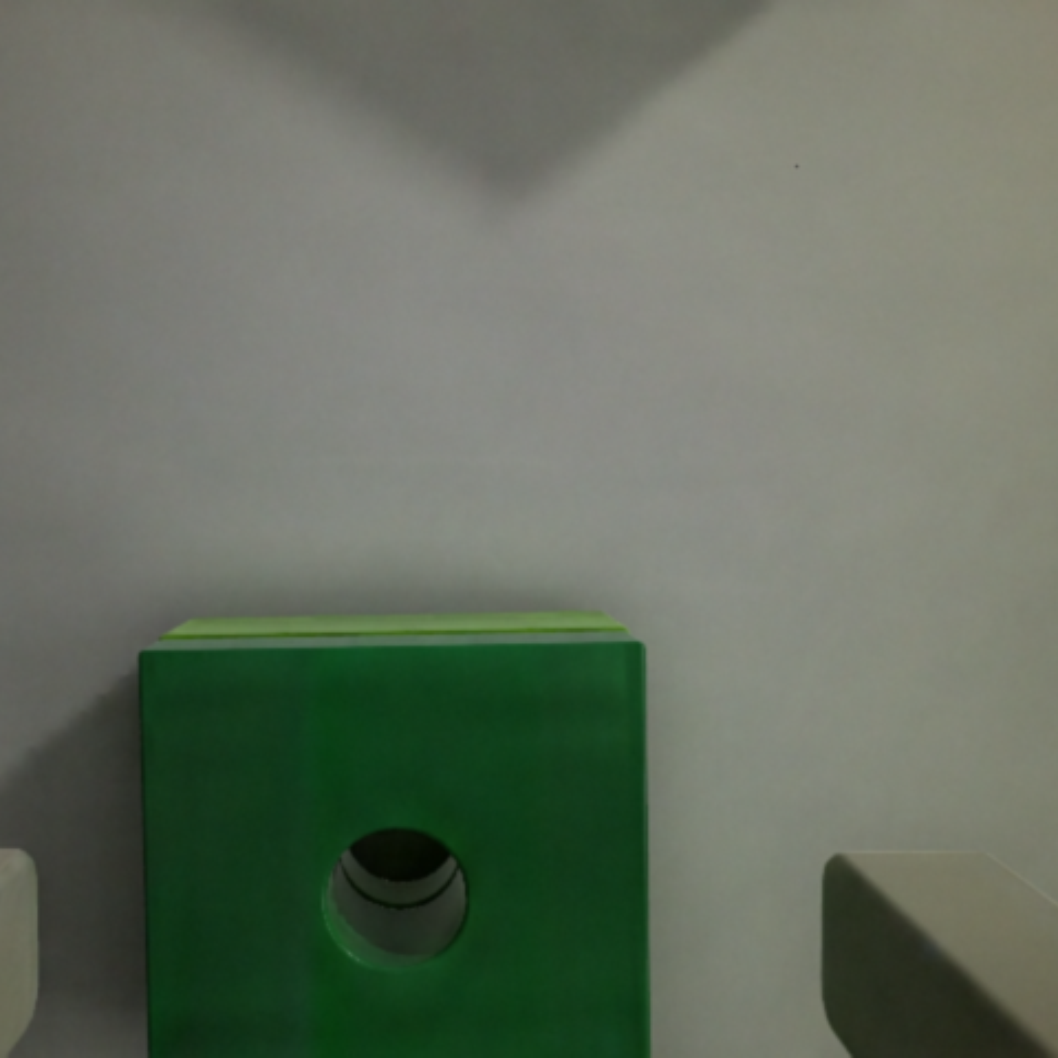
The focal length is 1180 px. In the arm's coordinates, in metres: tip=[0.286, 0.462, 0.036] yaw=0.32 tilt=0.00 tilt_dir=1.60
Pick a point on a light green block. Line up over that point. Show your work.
Light green block: at (598, 620)
Spot straight below the gripper: (429, 800)
Offset right in the picture: about 0.022 m
Offset up in the picture: about 0.028 m
Picture right, in the arm's axes = (cos(yaw), sin(yaw)) = (cos(0.32), sin(0.32)) = (0.949, 0.315)
Picture up, in the arm's axes = (-sin(yaw), cos(yaw)) = (-0.315, 0.949)
Move = offset right * picture right + offset up * picture up = 0.022 * (0.949, 0.315) + 0.028 * (-0.315, 0.949) = (0.012, 0.034) m
Goal = tip + move = (0.286, 0.462) + (0.012, 0.034) = (0.298, 0.496) m
Distance to move = sqrt(0.012^2 + 0.034^2) = 0.036 m
Lined up before the move (within 0.02 m)? 0.036 >= 0.02, so no
